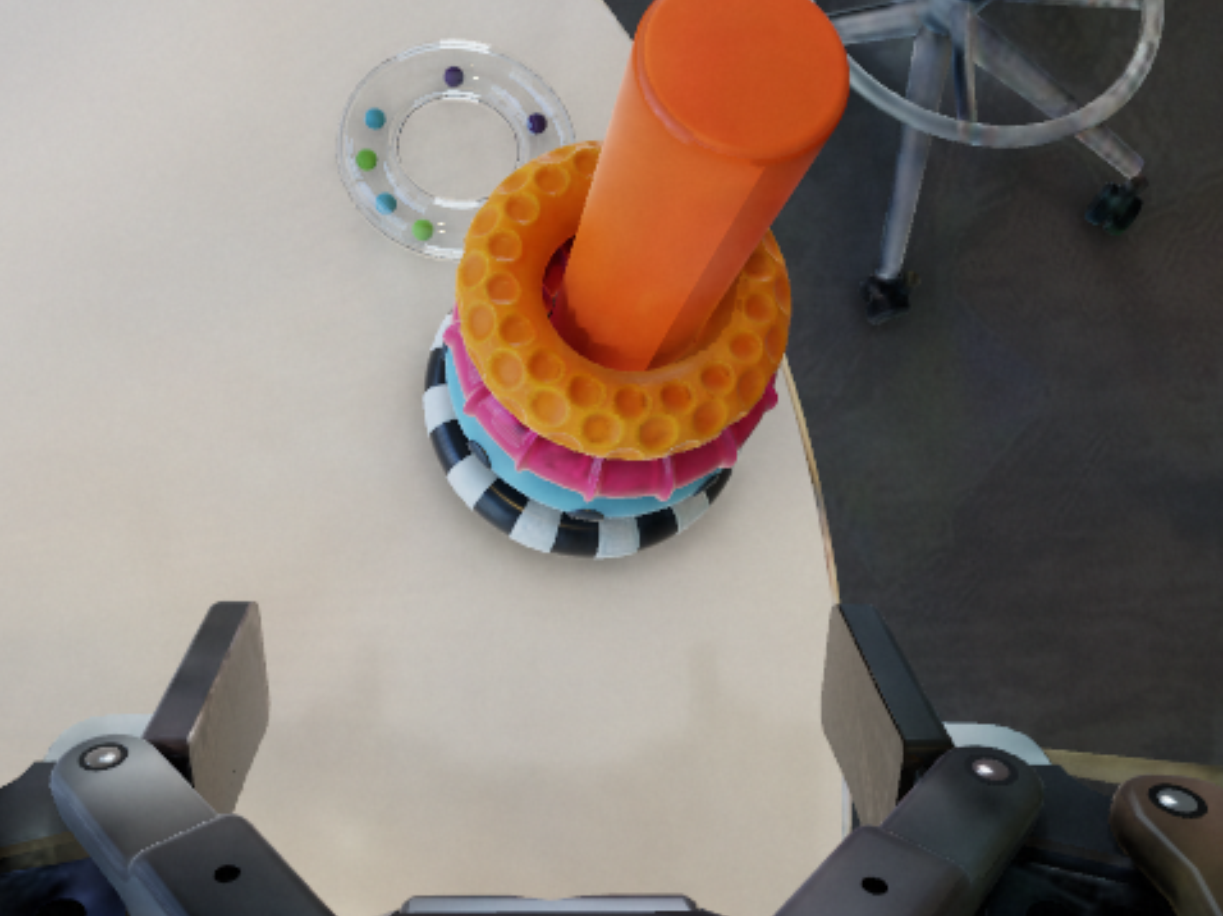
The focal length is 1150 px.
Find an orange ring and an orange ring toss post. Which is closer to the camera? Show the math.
Orange ring: pixel (546, 400), depth ~ 28.5 cm
Orange ring toss post: pixel (776, 67), depth ~ 20.5 cm
Compare the depths: 20.5 < 28.5
Answer: orange ring toss post
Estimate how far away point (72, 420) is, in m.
0.370
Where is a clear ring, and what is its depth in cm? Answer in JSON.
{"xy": [520, 108], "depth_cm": 39.9}
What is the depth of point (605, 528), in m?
0.355
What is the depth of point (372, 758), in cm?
35.4
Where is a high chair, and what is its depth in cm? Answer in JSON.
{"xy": [955, 8], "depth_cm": 146.2}
